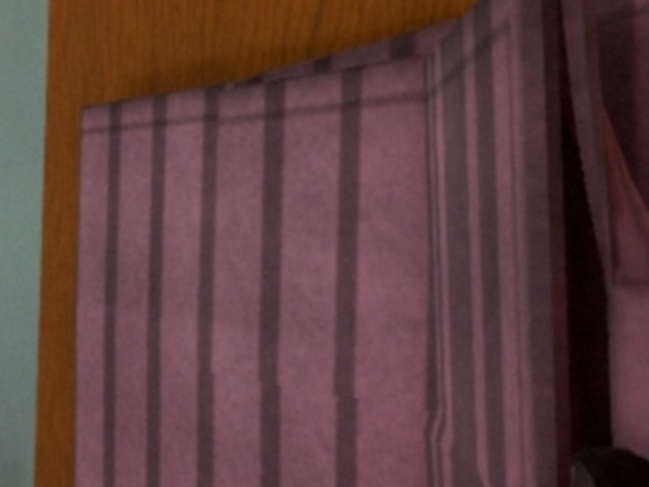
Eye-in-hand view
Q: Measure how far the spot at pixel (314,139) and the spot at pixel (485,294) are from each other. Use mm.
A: 83 millimetres or so.
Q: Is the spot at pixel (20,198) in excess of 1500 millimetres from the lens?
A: nope
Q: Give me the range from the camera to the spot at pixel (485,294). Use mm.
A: I'd estimate 150 millimetres.
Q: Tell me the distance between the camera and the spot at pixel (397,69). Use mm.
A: Approximately 205 millimetres.
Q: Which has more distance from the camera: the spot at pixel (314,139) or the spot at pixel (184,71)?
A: The spot at pixel (184,71) is deeper.
